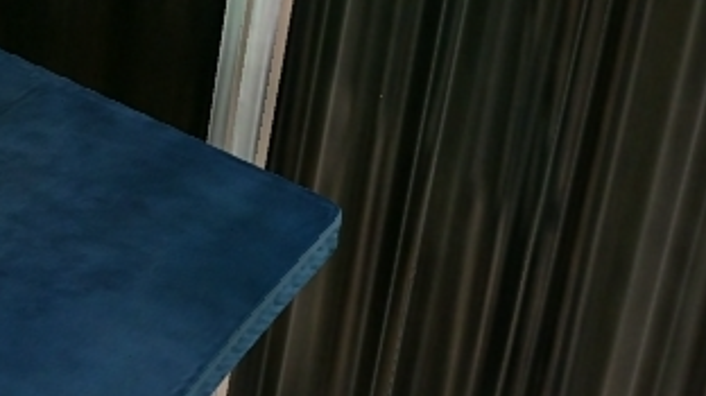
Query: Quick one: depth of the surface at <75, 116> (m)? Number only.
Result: 2.01
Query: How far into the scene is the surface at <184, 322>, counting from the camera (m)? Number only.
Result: 1.90
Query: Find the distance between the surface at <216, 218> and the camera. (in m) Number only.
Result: 1.96
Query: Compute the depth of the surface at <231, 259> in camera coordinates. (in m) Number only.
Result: 1.94
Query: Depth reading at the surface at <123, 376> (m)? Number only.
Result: 1.87
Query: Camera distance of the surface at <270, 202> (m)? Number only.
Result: 1.98
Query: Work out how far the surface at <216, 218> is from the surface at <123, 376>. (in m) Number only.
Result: 0.13
